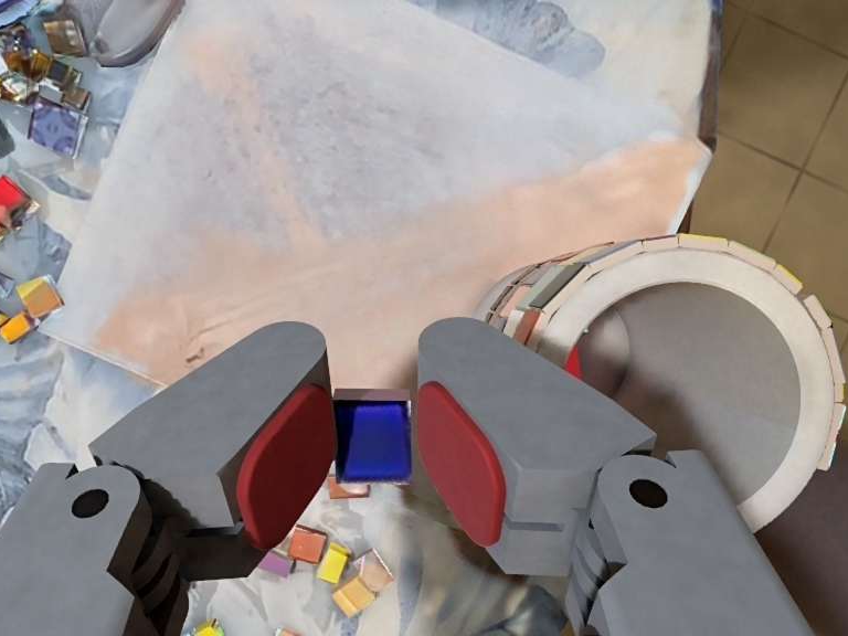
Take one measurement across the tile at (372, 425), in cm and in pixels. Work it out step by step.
Actual size ~ 2.5 cm
Edges: (372, 388), (372, 484)
Apparent size = 484 - 388 = 96 px
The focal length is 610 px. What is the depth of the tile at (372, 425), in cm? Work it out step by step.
Distance from the camera = focal length * actual size / apparent size = 610 * 2.5 / 96 = 15.9 cm
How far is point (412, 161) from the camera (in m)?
0.326
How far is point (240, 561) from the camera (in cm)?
12.5
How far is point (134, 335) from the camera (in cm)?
33.2
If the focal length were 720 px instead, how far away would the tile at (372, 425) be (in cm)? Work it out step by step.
Distance from the camera = focal length * actual size / apparent size = 720 * 2.5 / 96 = 18.8 cm
